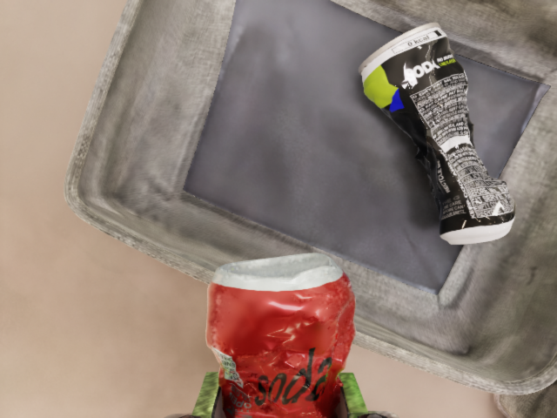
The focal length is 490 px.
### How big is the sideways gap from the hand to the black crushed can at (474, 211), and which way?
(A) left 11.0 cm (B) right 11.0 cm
B

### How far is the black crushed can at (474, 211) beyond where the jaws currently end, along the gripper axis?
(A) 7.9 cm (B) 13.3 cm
A

